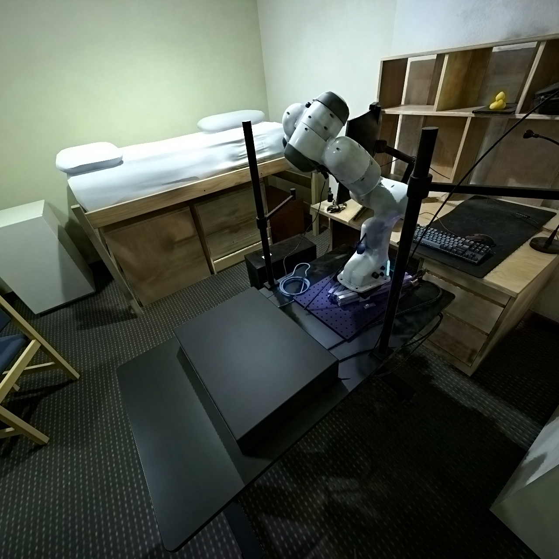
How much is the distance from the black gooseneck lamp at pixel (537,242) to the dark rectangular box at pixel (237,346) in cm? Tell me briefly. Best guess: 142cm.
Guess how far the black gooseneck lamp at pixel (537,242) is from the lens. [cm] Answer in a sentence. The depth is 121cm.
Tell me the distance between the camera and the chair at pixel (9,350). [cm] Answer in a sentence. It's 143cm away.
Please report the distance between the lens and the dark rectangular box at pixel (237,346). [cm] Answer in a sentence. I'd estimate 87cm.
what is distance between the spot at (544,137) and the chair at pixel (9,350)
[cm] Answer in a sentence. I get 267cm.
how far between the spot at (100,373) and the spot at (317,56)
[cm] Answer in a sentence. It comes to 308cm.
